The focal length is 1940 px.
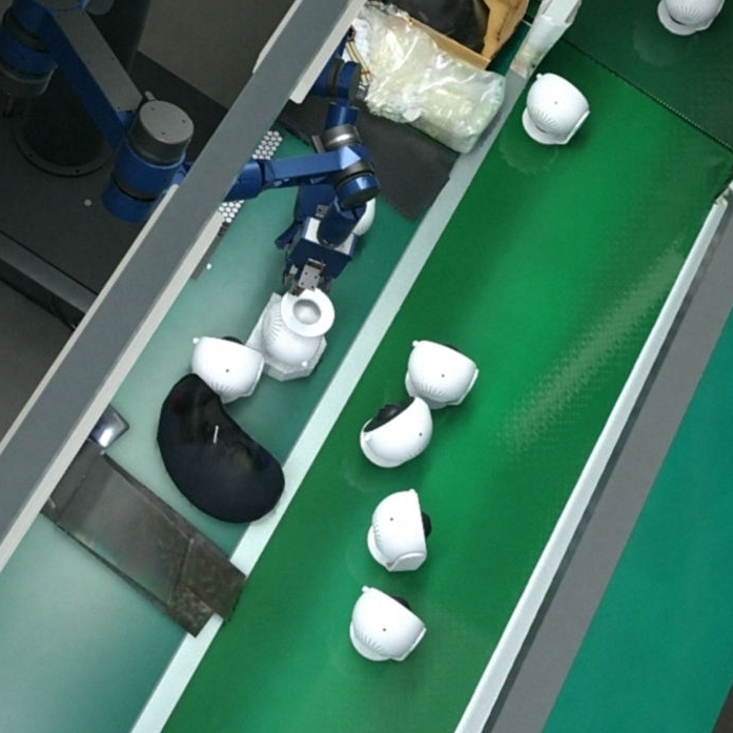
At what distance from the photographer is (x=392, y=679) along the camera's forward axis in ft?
9.812

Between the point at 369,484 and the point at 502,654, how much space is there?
1.124 feet

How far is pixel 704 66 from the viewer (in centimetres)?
366.3

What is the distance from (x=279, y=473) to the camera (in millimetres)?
2997

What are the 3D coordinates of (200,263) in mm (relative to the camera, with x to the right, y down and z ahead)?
(-273, -169, 3184)

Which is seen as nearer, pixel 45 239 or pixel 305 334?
pixel 305 334

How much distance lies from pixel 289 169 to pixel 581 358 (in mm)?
849

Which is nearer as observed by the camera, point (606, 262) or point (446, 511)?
point (446, 511)

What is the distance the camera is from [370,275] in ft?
10.725

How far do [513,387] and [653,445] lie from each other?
58.83 inches

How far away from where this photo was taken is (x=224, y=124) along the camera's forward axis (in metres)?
1.874

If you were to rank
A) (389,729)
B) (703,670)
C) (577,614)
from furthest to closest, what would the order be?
1. (703,670)
2. (389,729)
3. (577,614)

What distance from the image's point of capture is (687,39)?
367.9 cm

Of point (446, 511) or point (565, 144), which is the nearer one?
point (446, 511)

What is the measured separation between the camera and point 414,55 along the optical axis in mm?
3382

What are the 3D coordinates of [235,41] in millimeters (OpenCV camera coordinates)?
(-289, -715, 4268)

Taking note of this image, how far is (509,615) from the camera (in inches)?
121.65

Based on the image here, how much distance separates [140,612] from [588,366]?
905mm

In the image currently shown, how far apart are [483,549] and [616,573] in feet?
0.760

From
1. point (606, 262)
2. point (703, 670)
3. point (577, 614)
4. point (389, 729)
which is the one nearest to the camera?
point (577, 614)

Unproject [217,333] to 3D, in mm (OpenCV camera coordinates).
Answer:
(-242, -53, 3143)

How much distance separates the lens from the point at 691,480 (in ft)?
10.781

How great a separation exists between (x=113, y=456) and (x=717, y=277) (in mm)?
1374
